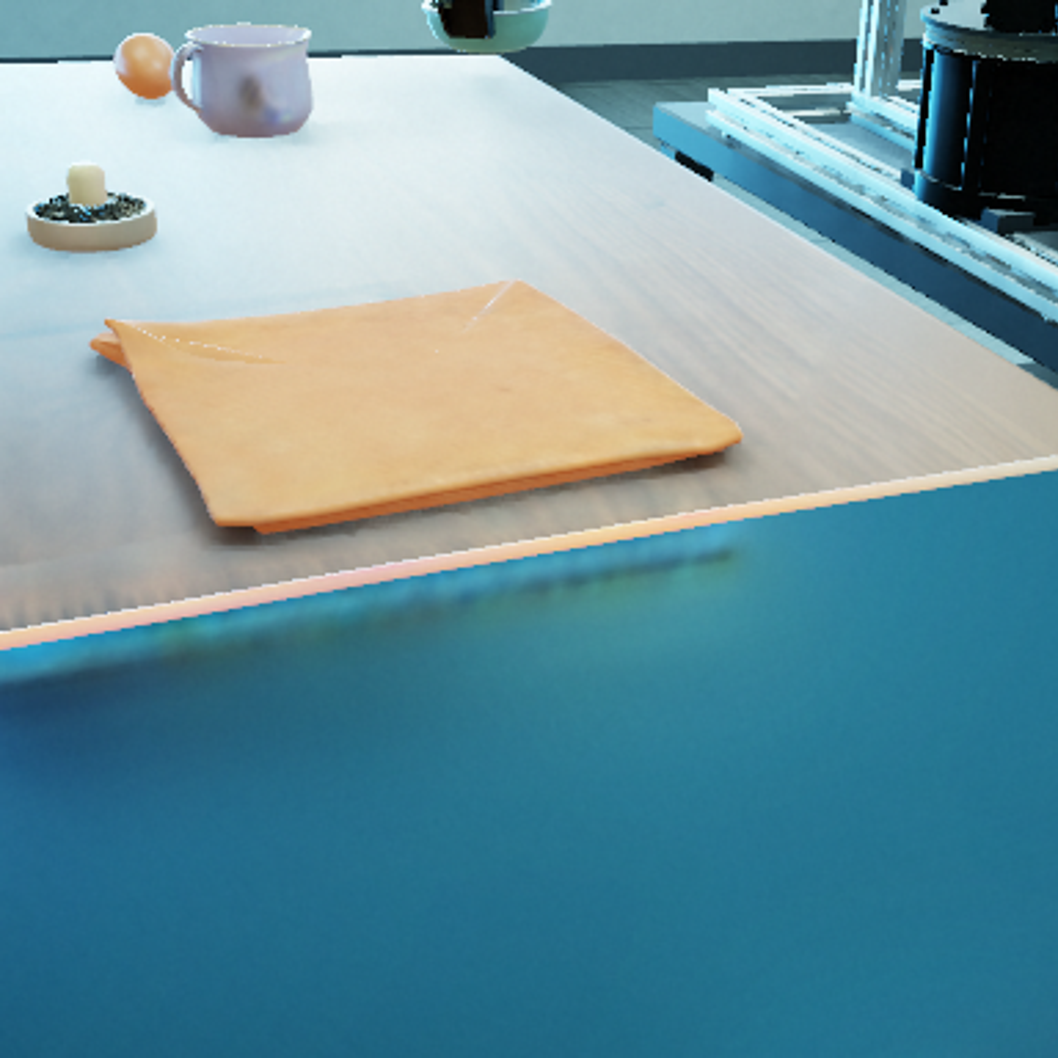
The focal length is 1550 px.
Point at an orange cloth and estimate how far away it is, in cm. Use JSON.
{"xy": [428, 425], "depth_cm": 42.9}
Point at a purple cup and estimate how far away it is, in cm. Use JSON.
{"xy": [257, 97], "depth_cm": 72.2}
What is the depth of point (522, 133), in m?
0.777
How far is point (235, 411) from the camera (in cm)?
43.0
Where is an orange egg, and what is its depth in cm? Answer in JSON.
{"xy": [136, 56], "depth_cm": 77.6}
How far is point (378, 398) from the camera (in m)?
0.444
